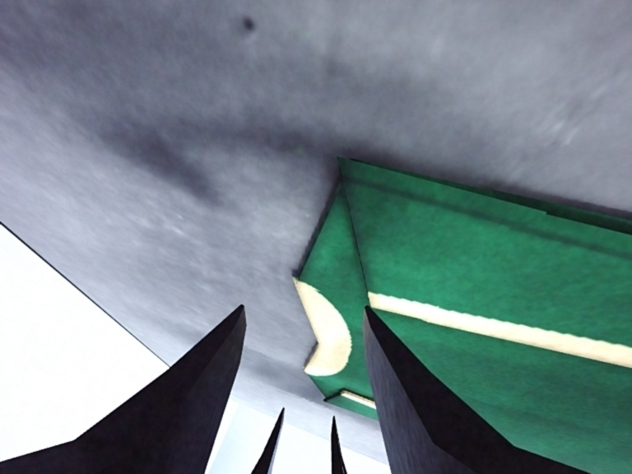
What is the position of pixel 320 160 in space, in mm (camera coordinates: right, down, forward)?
(2, -26, 100)

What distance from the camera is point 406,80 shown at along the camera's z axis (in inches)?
2.90

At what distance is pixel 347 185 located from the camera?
0.093 m

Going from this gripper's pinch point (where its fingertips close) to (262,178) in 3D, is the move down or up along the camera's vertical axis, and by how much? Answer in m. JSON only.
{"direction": "up", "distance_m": 0.055}

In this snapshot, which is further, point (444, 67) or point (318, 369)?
point (318, 369)

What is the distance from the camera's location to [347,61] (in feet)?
0.246

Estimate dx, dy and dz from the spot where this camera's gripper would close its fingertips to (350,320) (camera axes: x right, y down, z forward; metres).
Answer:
(0.026, 0.018, 0.055)

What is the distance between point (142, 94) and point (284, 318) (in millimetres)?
163

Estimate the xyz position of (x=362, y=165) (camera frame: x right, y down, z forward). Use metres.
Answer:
(0.014, -0.021, 0.088)

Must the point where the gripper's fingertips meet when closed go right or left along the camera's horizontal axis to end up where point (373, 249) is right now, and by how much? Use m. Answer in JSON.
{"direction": "right", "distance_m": 0.028}

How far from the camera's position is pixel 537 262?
91 mm

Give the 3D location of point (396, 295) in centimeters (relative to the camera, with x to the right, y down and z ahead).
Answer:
(3.5, 2.6, 12.9)

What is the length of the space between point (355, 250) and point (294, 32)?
78 mm

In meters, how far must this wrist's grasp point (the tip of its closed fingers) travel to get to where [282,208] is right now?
0.045

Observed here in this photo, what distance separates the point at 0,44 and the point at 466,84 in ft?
0.534

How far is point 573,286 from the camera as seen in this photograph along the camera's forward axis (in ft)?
0.305

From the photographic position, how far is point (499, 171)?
0.272ft

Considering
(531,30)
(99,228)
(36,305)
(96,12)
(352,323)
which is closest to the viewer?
(531,30)

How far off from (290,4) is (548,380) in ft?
0.638

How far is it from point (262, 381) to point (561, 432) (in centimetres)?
33.8

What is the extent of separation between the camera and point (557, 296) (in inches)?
3.87

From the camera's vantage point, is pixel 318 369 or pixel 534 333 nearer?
pixel 534 333

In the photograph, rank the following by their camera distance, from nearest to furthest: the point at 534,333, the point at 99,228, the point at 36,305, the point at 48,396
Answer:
the point at 534,333
the point at 99,228
the point at 36,305
the point at 48,396

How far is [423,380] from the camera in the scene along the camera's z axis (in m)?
0.077

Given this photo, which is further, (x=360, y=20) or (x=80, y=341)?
(x=80, y=341)

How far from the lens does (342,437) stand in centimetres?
56.8

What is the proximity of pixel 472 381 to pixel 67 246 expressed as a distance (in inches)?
13.23
